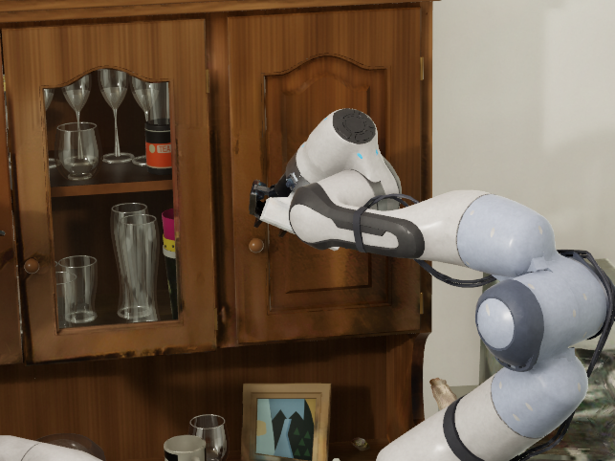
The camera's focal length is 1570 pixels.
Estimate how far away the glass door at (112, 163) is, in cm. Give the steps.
Real size: about 59.1 cm
Edges: (103, 23), (125, 358)
Size in the image = sqrt((125 - 103)^2 + (358 - 23)^2) = 336 px
Distance = focal length * real size / size in the image = 1570 * 59.1 / 336 = 276.2 cm
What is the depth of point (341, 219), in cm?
228.9
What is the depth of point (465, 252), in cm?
217.6
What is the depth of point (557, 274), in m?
2.115
